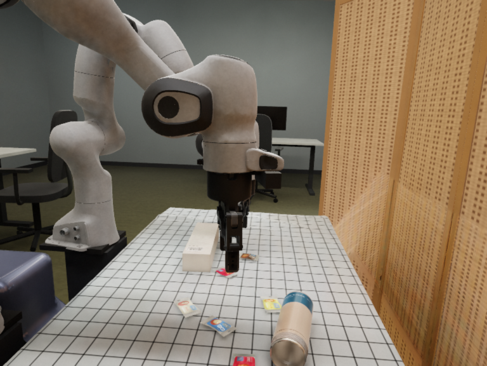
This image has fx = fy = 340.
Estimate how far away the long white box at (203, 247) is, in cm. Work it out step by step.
Actual size ~ 9.3 cm
Edges: (186, 244), (215, 250)
Size in pixels = sqrt((215 - 186)**2 + (250 - 244)**2) = 30 px
Depth = focal length * actual size / size in pixels = 340 * 9.3 / 30 = 105.4 cm
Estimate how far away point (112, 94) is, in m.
1.034
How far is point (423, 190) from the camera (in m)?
1.181
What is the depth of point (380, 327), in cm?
73.3
